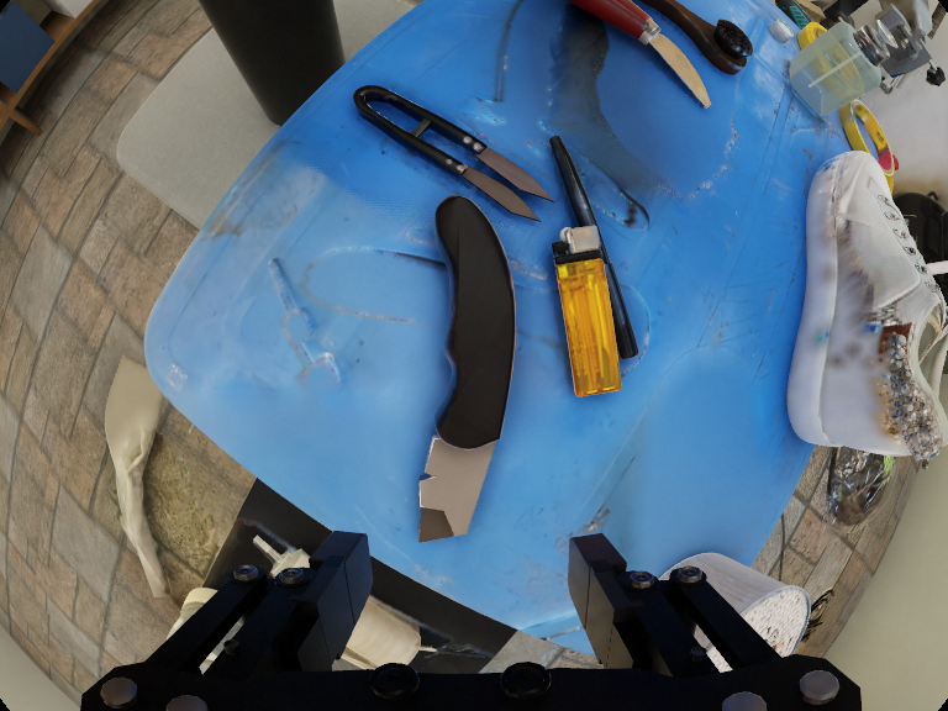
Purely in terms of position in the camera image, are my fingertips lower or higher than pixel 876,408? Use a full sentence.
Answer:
The fingertips are lower in the camera image.
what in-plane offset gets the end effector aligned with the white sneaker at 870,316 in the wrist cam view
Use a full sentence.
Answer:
The gripper is lined up with the white sneaker at 870,316 once it moves 246 millimeters to the right and 78 millimeters up.
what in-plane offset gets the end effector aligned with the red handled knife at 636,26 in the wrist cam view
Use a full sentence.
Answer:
The gripper is lined up with the red handled knife at 636,26 once it moves 110 millimeters to the right and 276 millimeters up.
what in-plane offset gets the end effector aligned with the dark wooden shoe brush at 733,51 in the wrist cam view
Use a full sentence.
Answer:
The gripper is lined up with the dark wooden shoe brush at 733,51 once it moves 197 millimeters to the right and 284 millimeters up.
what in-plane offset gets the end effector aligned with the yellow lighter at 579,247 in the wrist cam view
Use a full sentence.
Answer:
The gripper is lined up with the yellow lighter at 579,247 once it moves 51 millimeters to the right and 106 millimeters up.
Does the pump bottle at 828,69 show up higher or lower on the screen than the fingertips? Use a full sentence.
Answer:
In the shot, the pump bottle at 828,69 appears higher than the fingertips.
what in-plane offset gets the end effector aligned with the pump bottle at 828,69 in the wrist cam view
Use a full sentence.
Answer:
The gripper is lined up with the pump bottle at 828,69 once it moves 307 millimeters to the right and 301 millimeters up.
